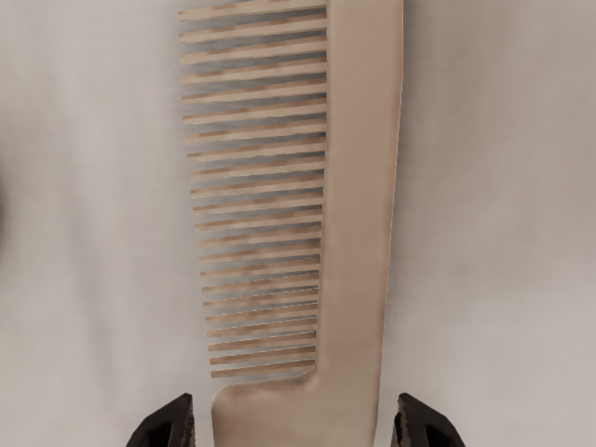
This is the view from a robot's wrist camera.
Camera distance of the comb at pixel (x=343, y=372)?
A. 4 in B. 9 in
A

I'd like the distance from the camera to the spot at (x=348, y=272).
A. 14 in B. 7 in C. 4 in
C

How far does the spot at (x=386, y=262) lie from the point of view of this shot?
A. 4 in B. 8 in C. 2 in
A

